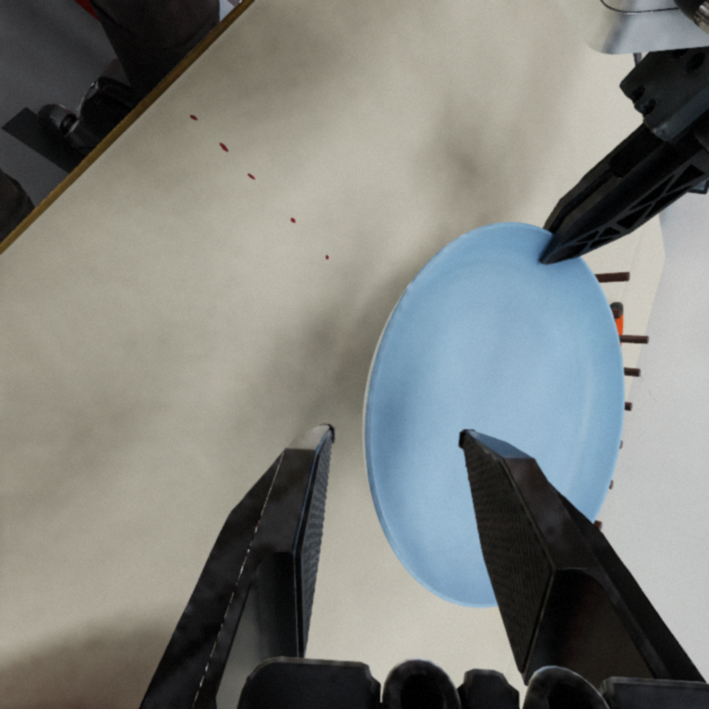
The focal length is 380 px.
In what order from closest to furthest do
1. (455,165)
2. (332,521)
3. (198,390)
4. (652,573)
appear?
(198,390) < (332,521) < (455,165) < (652,573)

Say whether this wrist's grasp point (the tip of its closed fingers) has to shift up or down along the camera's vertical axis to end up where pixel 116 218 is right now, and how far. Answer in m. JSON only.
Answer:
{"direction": "up", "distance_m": 0.083}

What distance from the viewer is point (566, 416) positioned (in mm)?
248

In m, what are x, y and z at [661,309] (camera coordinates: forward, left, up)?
(0.781, -0.634, 0.093)

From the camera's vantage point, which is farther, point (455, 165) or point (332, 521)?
point (455, 165)

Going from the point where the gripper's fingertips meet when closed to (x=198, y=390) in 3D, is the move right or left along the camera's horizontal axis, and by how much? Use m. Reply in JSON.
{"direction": "left", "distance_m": 0.087}

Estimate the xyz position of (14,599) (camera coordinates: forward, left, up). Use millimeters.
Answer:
(146, 131, -95)

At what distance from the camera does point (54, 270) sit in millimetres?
146

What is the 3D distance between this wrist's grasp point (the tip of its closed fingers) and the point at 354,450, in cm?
15.4

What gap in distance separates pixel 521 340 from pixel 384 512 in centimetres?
13.1

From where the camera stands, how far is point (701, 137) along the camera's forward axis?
134mm

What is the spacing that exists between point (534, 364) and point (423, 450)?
9.6 cm

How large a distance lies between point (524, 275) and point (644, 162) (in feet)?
0.246

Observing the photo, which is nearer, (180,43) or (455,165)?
(455,165)

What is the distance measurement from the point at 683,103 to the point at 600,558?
0.507 ft

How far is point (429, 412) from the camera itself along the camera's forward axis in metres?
0.192

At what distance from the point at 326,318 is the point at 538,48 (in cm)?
37.9

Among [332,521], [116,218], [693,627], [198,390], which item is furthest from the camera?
[693,627]

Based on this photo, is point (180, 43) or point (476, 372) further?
point (180, 43)

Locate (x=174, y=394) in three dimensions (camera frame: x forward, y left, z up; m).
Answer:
(0.178, 0.085, -0.019)

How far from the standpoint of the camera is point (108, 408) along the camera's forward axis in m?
0.161

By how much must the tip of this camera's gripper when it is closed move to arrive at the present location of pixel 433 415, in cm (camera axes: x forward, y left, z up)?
(8.4, -3.0, -0.5)

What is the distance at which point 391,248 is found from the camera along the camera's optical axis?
266 millimetres

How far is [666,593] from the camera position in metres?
0.552

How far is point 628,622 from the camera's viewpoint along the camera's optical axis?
0.047 metres

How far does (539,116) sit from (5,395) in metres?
0.486

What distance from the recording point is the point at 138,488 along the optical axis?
0.563 ft
